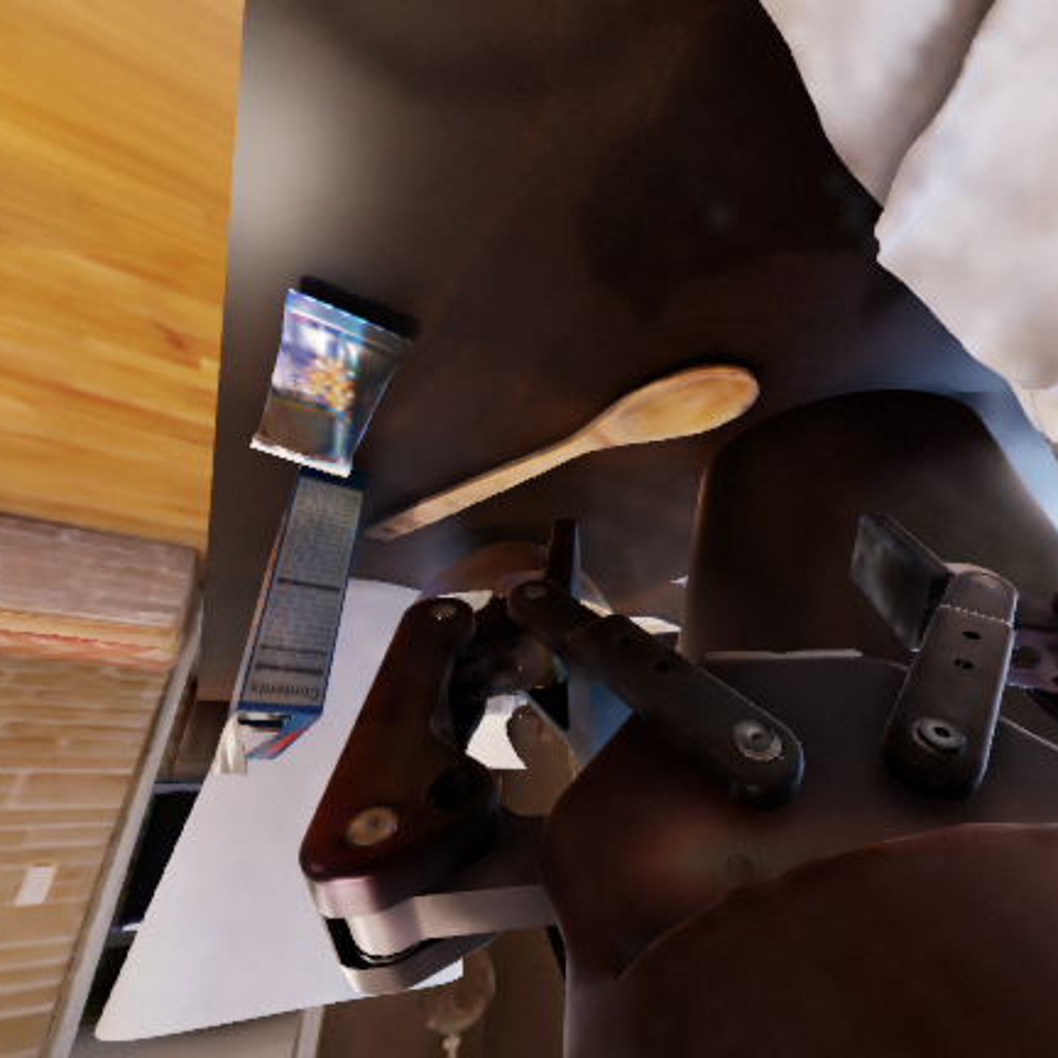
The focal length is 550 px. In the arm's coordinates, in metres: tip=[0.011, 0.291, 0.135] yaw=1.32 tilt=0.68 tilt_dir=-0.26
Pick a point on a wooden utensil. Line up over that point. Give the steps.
Wooden utensil: pixel (694, 410)
Spot straight below the gripper: (687, 284)
Offset right in the image ≈ 0.013 m
Offset up in the image ≈ -0.073 m
Image right, in the arm's axes = (cos(yaw), sin(yaw)) = (cos(1.32), sin(1.32)) = (0.248, 0.969)
Image up, in the arm's axes = (-sin(yaw), cos(yaw)) = (-0.969, 0.248)
Move = offset right * image right + offset up * image up = 0.013 * (0.248, 0.969) + (-0.073) * (-0.969, 0.248) = (0.074, -0.006) m
New position = tip + move = (0.011, 0.291) + (0.074, -0.006) = (0.085, 0.285) m
Distance to move = sqrt(0.074^2 + (-0.006)^2) = 0.074 m
Lined up already (within 0.02 m)? 0.074 >= 0.02, so no
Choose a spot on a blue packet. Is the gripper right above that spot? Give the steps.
Blue packet: pixel (326, 371)
Spot straight below the gripper: (687, 284)
Offset right in the image ≈ -0.151 m
Offset up in the image ≈ -0.024 m
Image right, in the arm's axes = (cos(yaw), sin(yaw)) = (cos(1.32), sin(1.32)) = (0.248, 0.969)
Image up, in the arm's axes = (-sin(yaw), cos(yaw)) = (-0.969, 0.248)
Move = offset right * image right + offset up * image up = -0.151 * (0.248, 0.969) + (-0.024) * (-0.969, 0.248) = (-0.014, -0.152) m
New position = tip + move = (0.011, 0.291) + (-0.014, -0.152) = (-0.003, 0.139) m
Distance to move = sqrt((-0.014)^2 + (-0.152)^2) = 0.153 m
Lined up (within 0.02 m)? 0.153 >= 0.02, so no
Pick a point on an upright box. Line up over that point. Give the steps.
Upright box: pixel (314, 520)
Spot straight below the gripper: (687, 284)
Offset right in the image ≈ -0.201 m
Offset up in the image ≈ -0.123 m
Image right, in the arm's axes = (cos(yaw), sin(yaw)) = (cos(1.32), sin(1.32)) = (0.248, 0.969)
Image up, in the arm's axes = (-sin(yaw), cos(yaw)) = (-0.969, 0.248)
Move = offset right * image right + offset up * image up = -0.201 * (0.248, 0.969) + (-0.123) * (-0.969, 0.248) = (0.069, -0.225) m
New position = tip + move = (0.011, 0.291) + (0.069, -0.225) = (0.080, 0.066) m
Distance to move = sqrt(0.069^2 + (-0.225)^2) = 0.235 m
Lined up already (within 0.02 m)? 0.235 >= 0.02, so no
